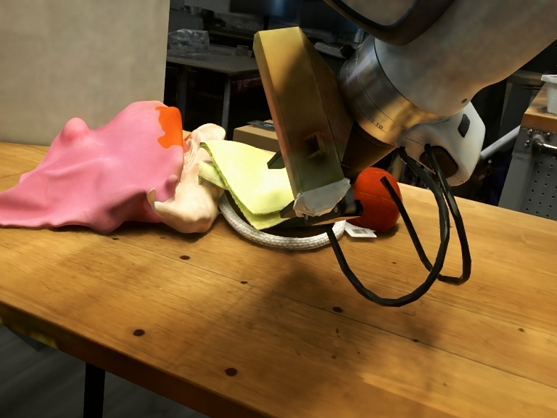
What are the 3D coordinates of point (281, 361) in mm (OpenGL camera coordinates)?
(2, -112, -392)

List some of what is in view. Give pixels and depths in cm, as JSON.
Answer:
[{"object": "white rope", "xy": [276, 241], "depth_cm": 56.5}]

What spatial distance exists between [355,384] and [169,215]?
26.9cm

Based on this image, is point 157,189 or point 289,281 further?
point 157,189

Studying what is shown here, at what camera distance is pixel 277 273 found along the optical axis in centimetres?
52.0

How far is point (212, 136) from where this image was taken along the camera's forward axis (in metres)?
0.718

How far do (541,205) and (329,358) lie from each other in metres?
1.116

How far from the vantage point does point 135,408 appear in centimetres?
153.2

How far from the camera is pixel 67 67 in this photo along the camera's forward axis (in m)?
0.767

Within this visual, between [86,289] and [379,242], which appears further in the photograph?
[379,242]

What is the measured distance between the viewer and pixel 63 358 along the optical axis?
1689 mm

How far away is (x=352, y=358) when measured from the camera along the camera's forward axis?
0.408m

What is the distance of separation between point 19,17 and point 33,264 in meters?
0.425

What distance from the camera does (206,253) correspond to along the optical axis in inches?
21.24

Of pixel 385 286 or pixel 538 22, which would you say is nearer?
pixel 538 22

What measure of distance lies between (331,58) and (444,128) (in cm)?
184.6

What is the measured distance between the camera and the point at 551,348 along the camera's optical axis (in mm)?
461

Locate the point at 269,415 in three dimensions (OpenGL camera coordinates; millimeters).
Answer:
(-6, -132, -340)
